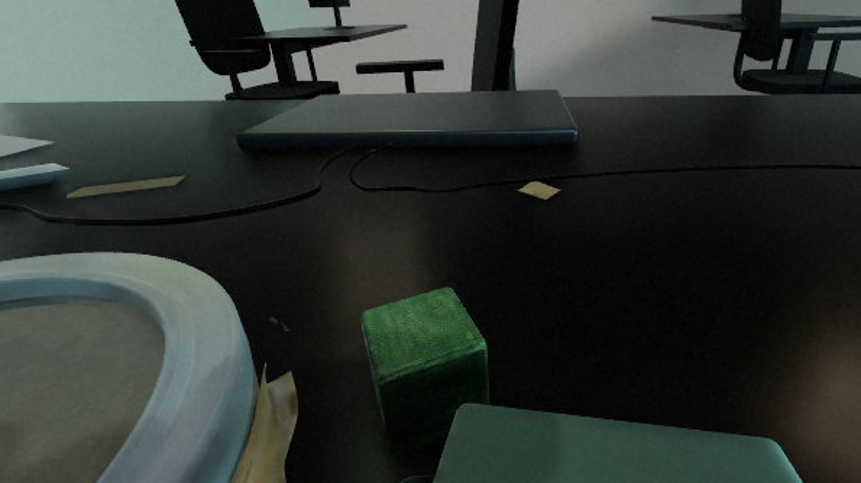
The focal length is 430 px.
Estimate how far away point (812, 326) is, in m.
0.156
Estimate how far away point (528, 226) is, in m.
0.232
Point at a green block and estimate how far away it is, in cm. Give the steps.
Position in the image: (449, 355)
Opposite edges: (373, 383), (487, 355)
Size in pixels = √((487 − 373)² + (383 − 355)²) = 117 px
Real size ≈ 2.9 cm
Depth = focal length × real size ÷ size in pixels = 430 × 2.9 ÷ 117 = 10.7 cm
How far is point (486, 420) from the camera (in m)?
0.083
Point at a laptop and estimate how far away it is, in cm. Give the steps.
Position in the image: (436, 125)
Opposite edges: (257, 124), (572, 117)
Size in pixels = √((572 − 257)² + (124 − 117)²) = 315 px
Real size ≈ 28.4 cm
Depth = focal length × real size ÷ size in pixels = 430 × 28.4 ÷ 315 = 38.8 cm
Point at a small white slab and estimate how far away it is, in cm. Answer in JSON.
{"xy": [20, 174], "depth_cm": 29.9}
